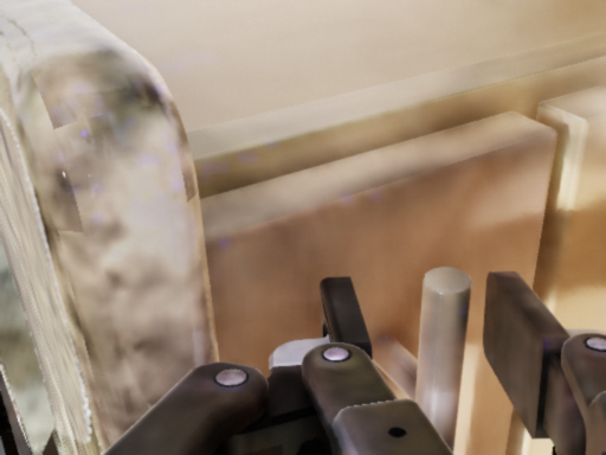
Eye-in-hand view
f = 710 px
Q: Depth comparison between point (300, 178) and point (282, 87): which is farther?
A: point (282, 87)
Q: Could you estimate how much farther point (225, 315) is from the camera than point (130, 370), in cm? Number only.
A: 4.2
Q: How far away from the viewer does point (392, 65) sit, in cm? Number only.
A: 22.5
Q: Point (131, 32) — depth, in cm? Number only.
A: 26.7
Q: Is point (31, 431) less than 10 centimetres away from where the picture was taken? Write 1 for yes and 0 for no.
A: 0
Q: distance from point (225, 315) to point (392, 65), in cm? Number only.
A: 10.4
